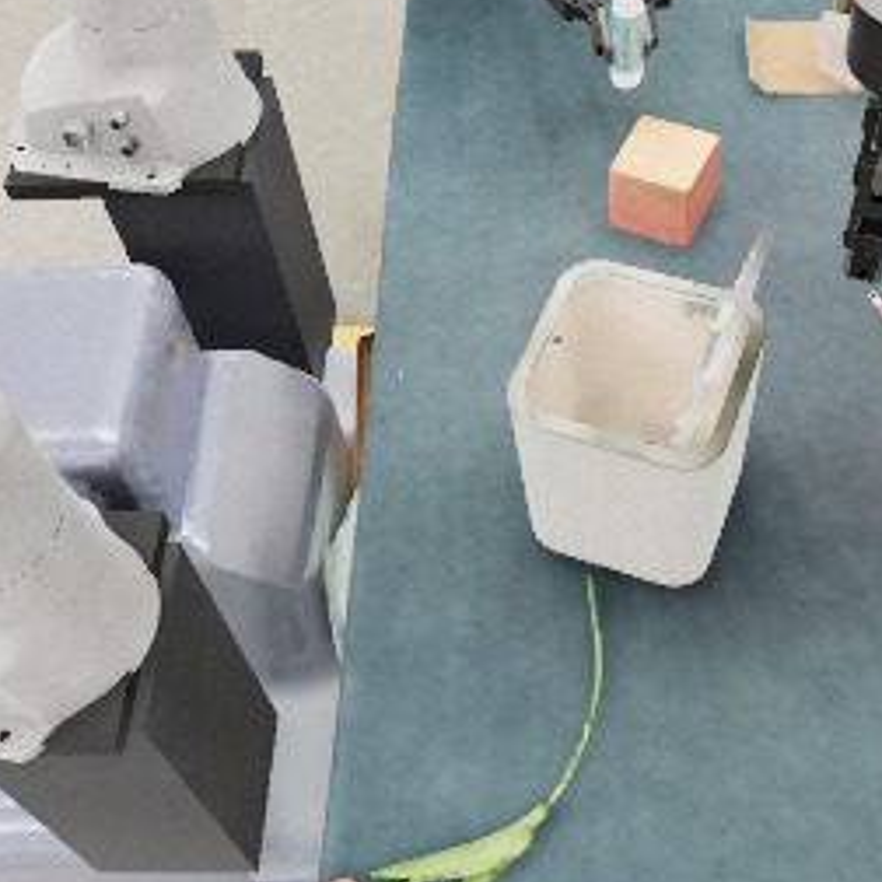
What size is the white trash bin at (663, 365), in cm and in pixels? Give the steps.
True size: about 20.0 cm
Opposite edges: (599, 563), (653, 273)
Apparent size = sqrt((653 - 599)^2 + (563 - 273)^2) = 295 px
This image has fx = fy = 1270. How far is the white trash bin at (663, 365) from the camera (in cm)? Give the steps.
Depth = focal length * true size / apparent size = 1270 * 20.0 / 295 = 86.1 cm
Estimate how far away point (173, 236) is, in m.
1.178
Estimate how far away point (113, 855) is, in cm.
105.8
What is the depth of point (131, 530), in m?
0.894
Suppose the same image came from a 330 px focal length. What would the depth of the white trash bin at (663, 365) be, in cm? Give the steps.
Depth = focal length * true size / apparent size = 330 * 20.0 / 295 = 22.4 cm
